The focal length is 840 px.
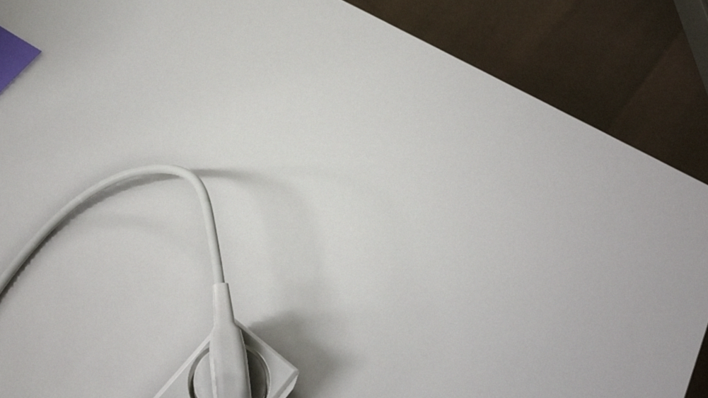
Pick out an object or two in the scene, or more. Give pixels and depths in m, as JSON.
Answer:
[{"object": "white power cord", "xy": [8, 273], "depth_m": 0.457}]

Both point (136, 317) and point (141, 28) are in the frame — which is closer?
point (136, 317)

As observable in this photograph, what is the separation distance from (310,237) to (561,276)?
0.154 meters

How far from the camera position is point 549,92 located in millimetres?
1466

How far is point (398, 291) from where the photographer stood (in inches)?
19.43

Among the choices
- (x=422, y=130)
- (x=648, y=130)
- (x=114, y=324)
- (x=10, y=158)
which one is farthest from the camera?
(x=648, y=130)

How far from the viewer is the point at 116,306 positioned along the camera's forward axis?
1.524ft

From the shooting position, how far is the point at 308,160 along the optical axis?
521mm

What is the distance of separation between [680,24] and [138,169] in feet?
4.456

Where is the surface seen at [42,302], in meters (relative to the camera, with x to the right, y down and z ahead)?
(-0.172, 0.057, 0.459)

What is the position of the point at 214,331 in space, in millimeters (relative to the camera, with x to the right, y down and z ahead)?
(-68, 65, 407)

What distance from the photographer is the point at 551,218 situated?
0.530 metres

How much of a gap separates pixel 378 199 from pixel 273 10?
154 mm

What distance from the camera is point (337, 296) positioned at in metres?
0.487

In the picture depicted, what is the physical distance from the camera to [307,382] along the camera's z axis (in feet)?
1.518

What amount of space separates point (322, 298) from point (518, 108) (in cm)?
19.0

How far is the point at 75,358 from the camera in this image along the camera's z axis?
449 millimetres

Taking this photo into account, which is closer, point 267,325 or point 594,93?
point 267,325
